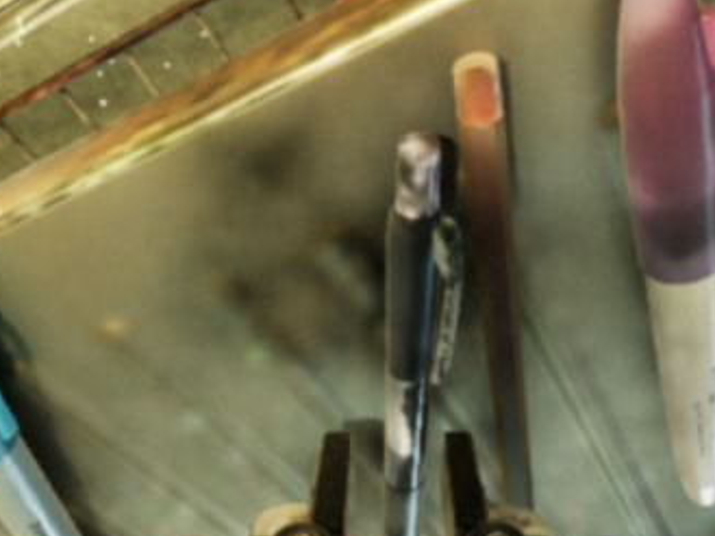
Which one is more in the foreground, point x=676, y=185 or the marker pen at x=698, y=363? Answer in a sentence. For point x=676, y=185 versus the marker pen at x=698, y=363, closer to the camera is point x=676, y=185.
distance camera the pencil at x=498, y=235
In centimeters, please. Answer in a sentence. The pencil at x=498, y=235 is at a depth of 14.3 cm.
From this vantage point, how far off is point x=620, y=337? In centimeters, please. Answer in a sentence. The camera sees point x=620, y=337 at a depth of 17.2 cm.
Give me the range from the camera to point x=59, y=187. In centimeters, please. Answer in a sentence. Point x=59, y=187 has a depth from the camera of 14.9 cm.
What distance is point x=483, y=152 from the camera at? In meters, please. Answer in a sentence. Seen from the camera, point x=483, y=152 lies at a depth of 0.132 m.
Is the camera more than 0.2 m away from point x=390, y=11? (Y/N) N
